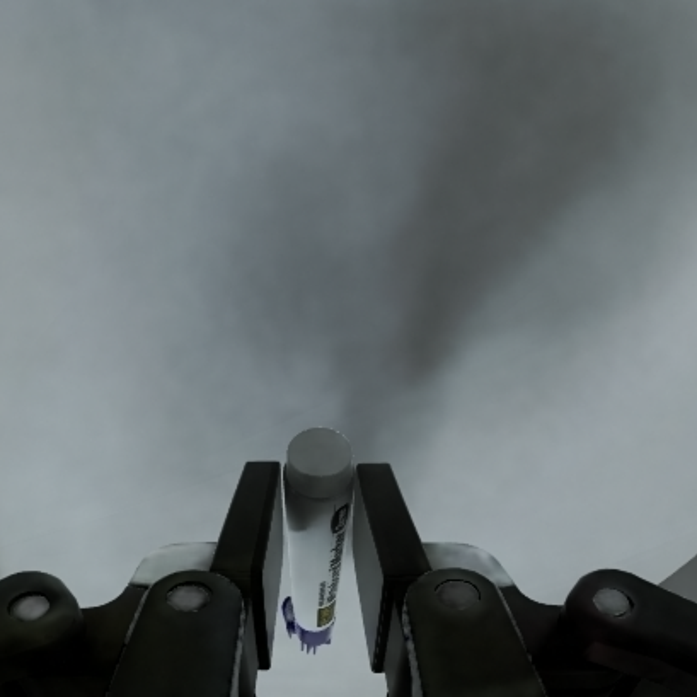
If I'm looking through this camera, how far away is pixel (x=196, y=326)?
About 0.121 m.
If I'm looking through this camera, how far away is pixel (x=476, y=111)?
About 0.094 m.
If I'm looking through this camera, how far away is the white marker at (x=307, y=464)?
About 0.076 m.
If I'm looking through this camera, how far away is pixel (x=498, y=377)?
About 0.140 m.
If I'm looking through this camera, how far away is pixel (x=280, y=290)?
About 0.118 m.
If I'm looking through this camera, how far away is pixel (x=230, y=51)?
About 0.082 m.
